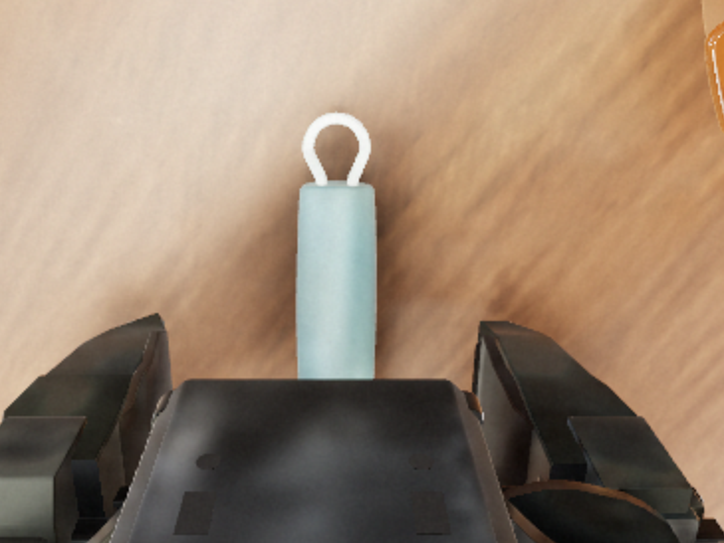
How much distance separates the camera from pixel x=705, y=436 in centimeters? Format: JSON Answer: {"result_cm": 15.8}
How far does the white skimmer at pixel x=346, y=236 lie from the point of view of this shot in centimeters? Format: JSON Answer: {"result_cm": 12.8}
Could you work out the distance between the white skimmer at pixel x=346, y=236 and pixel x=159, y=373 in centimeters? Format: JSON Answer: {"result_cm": 3.7}
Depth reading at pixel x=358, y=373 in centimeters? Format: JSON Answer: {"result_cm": 13.4}
